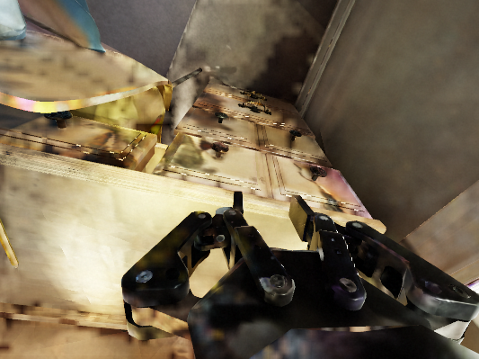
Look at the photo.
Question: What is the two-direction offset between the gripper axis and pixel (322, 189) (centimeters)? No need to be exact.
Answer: It's 13 cm right and 5 cm down.

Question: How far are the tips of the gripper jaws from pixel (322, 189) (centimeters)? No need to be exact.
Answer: I'd put it at 21 cm.

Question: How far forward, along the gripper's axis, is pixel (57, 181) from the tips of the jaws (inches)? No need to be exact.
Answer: 3 in more.

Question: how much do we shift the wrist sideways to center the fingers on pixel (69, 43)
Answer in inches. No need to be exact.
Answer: It comes to 10 in left.

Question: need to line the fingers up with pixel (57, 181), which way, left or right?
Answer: left

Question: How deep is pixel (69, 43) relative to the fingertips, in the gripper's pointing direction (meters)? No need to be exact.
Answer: Pixel (69, 43): 0.15 m.

